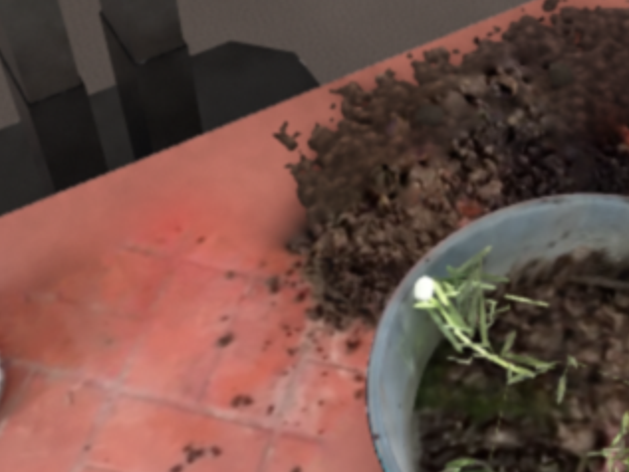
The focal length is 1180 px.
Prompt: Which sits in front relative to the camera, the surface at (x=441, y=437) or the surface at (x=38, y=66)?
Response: surface at (x=441, y=437)

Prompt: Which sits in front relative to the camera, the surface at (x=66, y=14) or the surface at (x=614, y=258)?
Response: surface at (x=614, y=258)

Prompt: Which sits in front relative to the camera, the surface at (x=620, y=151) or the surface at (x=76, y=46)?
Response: surface at (x=620, y=151)

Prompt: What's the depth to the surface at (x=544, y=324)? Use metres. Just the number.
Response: 0.605

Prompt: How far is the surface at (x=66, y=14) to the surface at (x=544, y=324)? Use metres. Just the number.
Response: 1.486

